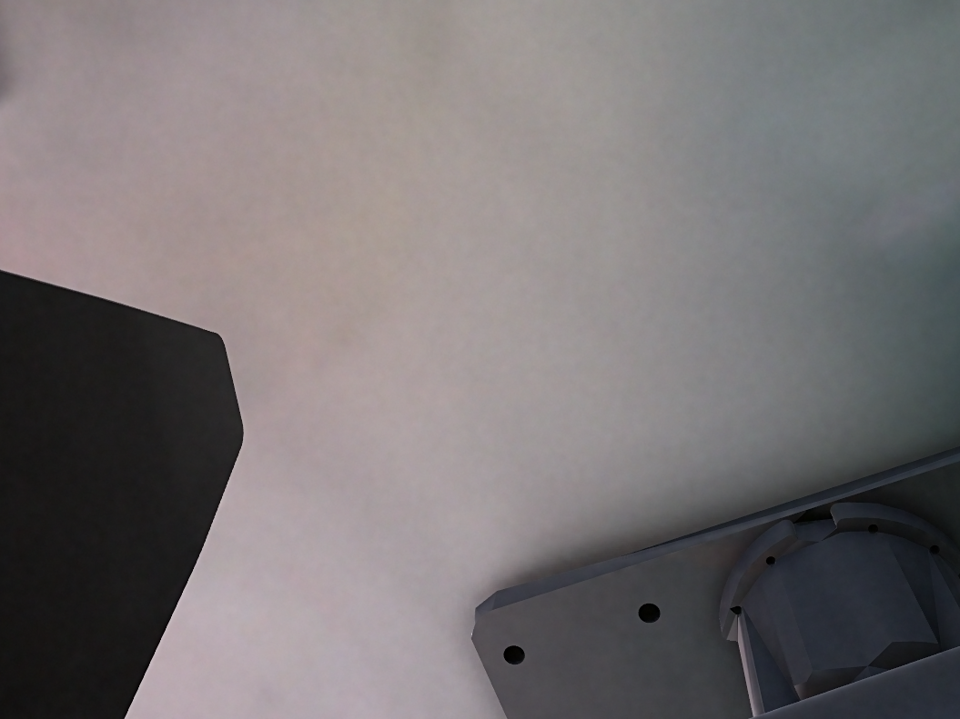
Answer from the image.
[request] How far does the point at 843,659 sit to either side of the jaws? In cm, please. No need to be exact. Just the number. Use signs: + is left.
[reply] -5
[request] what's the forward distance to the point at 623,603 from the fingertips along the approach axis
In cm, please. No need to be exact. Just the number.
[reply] 12
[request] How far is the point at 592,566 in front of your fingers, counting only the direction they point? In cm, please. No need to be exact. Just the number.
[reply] 12
